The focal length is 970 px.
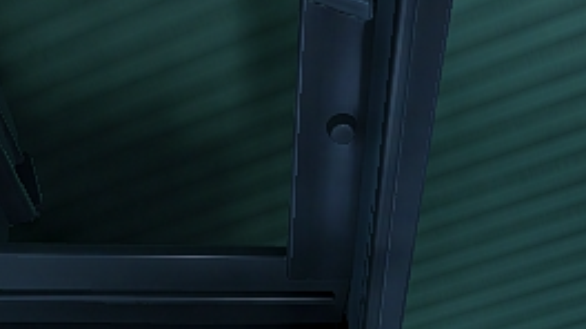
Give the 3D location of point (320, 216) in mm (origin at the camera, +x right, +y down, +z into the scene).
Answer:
(4, 7, 136)

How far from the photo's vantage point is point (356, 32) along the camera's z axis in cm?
12.1

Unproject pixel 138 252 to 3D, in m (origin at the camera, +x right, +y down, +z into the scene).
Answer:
(-0.023, 0.013, 0.141)

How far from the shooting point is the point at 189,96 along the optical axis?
198mm

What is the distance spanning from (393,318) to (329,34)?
39 millimetres

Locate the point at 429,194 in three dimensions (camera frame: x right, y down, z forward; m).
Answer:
(0.029, 0.007, 0.213)

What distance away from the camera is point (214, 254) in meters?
0.14

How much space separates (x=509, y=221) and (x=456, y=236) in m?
0.01

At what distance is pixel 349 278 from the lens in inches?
5.68

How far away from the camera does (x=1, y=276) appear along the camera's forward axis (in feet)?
0.46

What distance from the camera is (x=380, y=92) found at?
0.374 ft

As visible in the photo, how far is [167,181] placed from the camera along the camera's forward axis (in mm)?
209

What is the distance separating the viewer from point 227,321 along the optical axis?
0.481 feet

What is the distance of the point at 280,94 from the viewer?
0.20m
